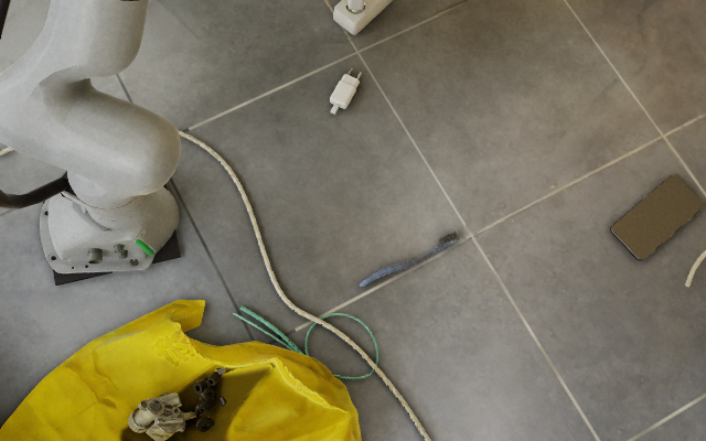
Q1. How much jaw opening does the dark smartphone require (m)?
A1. 0.08

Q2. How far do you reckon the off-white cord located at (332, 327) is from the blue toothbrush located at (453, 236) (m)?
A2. 0.25

